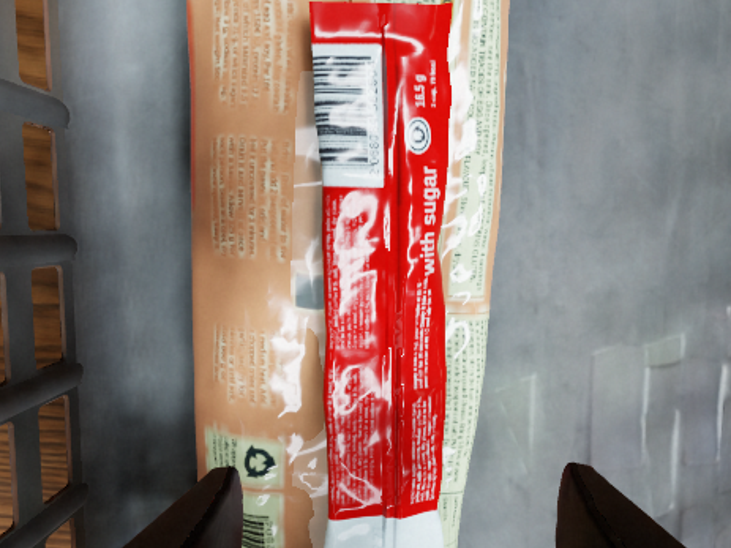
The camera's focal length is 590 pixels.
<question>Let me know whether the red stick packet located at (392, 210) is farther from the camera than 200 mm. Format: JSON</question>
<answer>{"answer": false}</answer>
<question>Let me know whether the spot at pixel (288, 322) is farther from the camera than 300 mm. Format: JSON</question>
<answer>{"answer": false}</answer>
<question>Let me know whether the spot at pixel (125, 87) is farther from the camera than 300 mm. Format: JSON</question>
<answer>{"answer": false}</answer>
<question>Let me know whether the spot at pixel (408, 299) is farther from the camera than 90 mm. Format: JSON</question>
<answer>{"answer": true}</answer>
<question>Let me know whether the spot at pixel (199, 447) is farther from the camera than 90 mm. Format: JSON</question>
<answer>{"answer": true}</answer>
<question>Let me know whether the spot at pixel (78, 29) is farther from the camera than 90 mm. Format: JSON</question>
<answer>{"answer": true}</answer>
